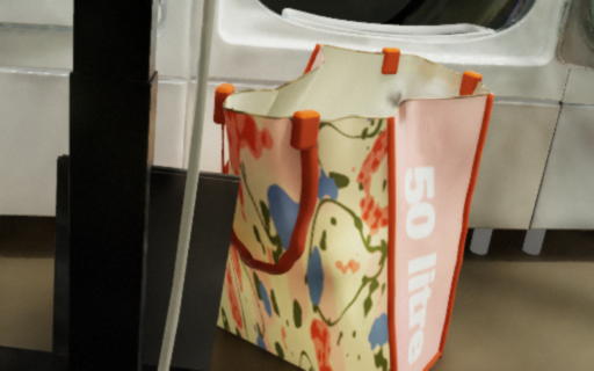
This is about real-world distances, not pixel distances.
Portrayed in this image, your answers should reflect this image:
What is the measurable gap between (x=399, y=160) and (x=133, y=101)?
1.247ft

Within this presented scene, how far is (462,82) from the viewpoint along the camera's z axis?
3.682ft

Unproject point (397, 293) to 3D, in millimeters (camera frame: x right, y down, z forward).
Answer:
(136, 147, 955)

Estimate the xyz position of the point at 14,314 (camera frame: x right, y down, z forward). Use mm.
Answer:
(-443, 203, 1104)

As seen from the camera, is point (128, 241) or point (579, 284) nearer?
point (128, 241)

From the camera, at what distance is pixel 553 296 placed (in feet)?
4.391

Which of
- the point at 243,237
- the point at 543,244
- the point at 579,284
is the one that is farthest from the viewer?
the point at 543,244

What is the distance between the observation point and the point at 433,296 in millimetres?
1025

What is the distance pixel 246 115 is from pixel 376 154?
207 mm

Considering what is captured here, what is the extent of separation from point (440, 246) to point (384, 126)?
8.75 inches

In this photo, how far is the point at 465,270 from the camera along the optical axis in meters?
1.395

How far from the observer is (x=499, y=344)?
116.9cm

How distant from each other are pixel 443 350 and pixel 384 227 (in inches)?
13.01

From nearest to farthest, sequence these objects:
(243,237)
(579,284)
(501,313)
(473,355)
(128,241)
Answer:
(128,241)
(243,237)
(473,355)
(501,313)
(579,284)

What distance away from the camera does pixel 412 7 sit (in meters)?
1.796

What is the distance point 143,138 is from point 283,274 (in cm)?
29.6

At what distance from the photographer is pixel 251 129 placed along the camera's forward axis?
769mm

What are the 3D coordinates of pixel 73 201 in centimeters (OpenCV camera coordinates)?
(-23.3, 1.6, 73.4)

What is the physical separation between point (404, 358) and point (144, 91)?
0.545 metres

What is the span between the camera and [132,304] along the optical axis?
77.7 cm

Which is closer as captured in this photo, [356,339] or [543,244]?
[356,339]

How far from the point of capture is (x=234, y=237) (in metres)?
0.893

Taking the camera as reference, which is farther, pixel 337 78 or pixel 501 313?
pixel 501 313
